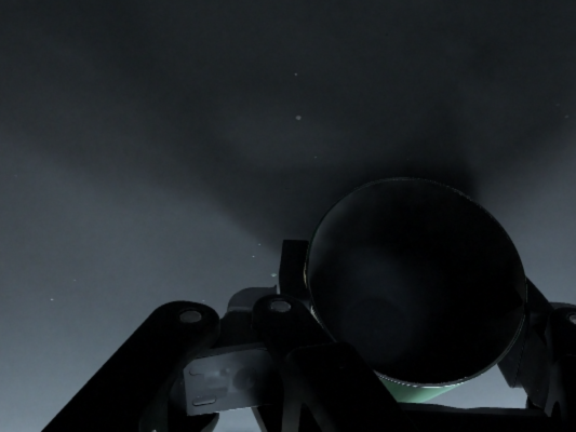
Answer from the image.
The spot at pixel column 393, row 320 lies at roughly 185 mm from the camera.
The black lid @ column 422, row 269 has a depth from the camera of 184 mm.
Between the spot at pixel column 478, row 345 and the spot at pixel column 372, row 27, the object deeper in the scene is the spot at pixel column 478, row 345.
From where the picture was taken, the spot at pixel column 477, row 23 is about 113 mm away.
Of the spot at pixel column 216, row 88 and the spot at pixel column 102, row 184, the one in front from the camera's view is the spot at pixel column 216, row 88.
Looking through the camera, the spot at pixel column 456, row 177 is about 156 mm away.
